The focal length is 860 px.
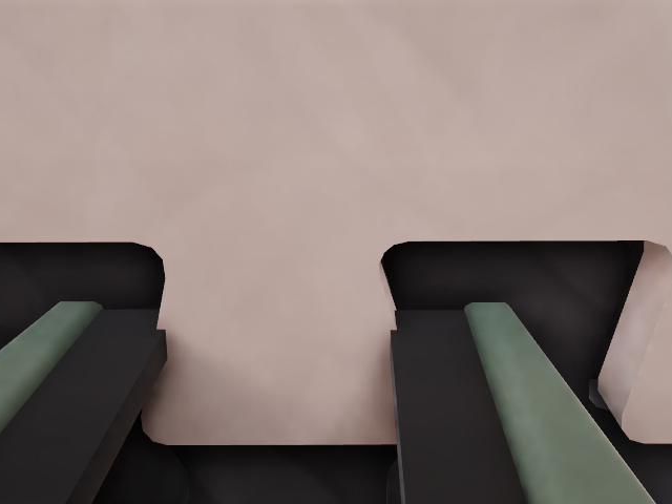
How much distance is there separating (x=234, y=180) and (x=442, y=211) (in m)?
0.019

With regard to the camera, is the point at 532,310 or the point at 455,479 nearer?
the point at 455,479

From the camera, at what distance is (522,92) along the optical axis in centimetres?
7.3

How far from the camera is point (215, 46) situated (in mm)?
73

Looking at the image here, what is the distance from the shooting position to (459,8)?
7.1 cm

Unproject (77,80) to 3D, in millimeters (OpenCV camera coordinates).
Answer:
(-22, -15, 74)

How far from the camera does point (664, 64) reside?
0.237 feet

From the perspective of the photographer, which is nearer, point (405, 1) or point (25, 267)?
point (405, 1)

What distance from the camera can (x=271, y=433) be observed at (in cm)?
8.3

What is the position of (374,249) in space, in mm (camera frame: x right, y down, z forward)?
(3, 0, 78)

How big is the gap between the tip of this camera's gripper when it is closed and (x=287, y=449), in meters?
0.013

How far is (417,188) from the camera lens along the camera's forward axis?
0.249 feet

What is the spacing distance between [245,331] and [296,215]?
0.040ft

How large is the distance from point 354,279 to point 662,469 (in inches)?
1.82

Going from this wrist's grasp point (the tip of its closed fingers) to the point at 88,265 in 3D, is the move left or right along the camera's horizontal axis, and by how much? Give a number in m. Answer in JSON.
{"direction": "left", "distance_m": 0.021}

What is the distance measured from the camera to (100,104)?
0.074 metres

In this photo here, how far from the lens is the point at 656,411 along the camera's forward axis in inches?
3.21

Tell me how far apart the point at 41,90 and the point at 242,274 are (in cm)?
2.3

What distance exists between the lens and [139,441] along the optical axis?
0.278 ft

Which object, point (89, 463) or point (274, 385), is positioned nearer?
point (89, 463)

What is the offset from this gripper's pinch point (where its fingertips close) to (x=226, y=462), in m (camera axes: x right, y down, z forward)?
(-0.007, 0.008, 0.012)

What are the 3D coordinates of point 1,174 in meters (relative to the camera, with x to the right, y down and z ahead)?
(-0.029, -0.007, 0.076)

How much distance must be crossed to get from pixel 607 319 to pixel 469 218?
26 mm
